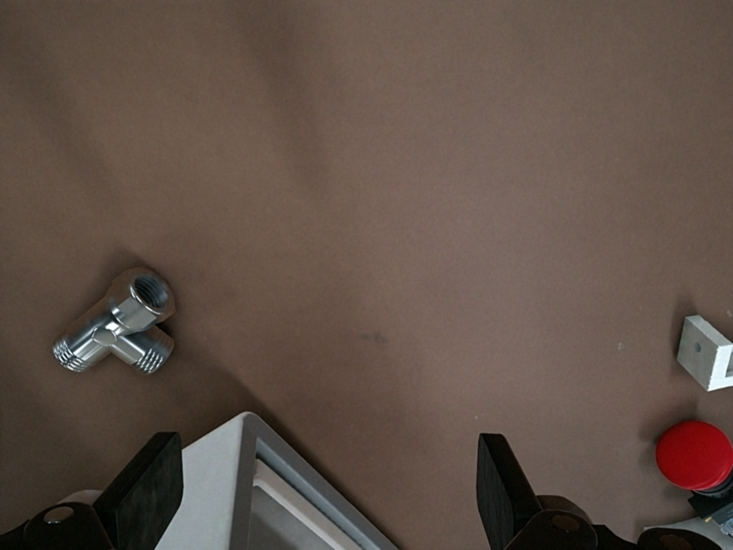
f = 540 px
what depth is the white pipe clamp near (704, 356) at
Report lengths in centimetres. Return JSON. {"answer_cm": 27.1}
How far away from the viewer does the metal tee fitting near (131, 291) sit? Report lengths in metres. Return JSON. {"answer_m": 0.224}
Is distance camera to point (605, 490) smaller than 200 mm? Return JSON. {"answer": false}
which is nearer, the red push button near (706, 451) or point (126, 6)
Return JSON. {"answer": "point (126, 6)"}
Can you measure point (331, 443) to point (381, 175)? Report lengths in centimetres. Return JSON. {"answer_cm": 15.8}
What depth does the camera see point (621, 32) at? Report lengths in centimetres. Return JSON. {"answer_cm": 21.4}
